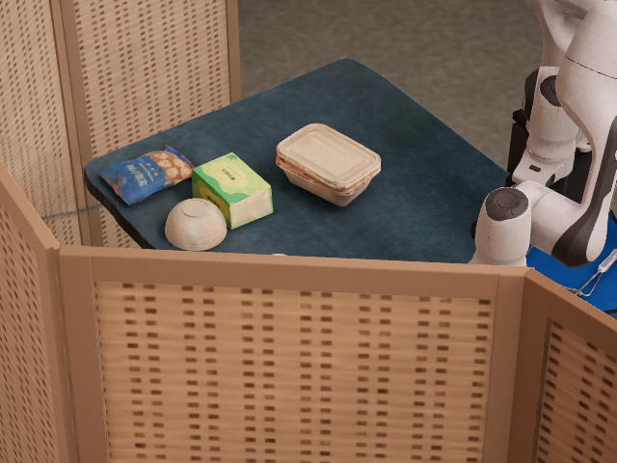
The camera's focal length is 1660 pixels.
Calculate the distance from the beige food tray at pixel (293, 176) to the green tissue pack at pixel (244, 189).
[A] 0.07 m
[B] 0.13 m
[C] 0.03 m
B
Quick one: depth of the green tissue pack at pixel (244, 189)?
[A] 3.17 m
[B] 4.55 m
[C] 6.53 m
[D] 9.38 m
A
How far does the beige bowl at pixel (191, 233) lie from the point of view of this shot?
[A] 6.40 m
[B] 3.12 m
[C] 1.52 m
B
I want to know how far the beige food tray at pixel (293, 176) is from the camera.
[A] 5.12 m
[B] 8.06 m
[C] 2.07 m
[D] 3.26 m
D
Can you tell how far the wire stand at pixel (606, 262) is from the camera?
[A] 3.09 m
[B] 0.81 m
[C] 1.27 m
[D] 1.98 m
A
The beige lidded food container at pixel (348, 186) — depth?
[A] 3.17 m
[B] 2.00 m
A
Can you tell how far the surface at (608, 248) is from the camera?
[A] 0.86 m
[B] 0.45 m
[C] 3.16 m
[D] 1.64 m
C
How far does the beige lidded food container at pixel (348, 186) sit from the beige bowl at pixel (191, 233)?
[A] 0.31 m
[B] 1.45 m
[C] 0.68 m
A
